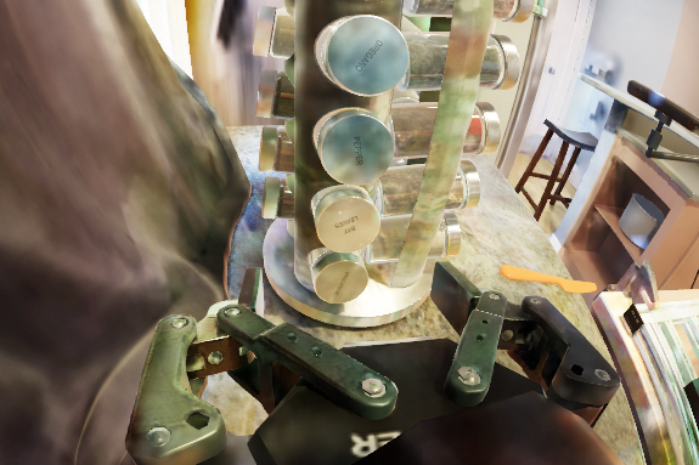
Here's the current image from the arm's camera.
| the spice jar at [367, 156] distance from fingertips | 7 centimetres |
| gripper lateral delta to the orange knife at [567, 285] | Right: 34 centimetres |
| pixel [383, 33] left-right relation to gripper | Right |
| L/R of pixel [296, 287] w.r.t. gripper | Left |
| pixel [133, 389] lateral position vs fingertips | Left: 16 centimetres |
| the orange knife approach depth from the gripper tips | 13 centimetres |
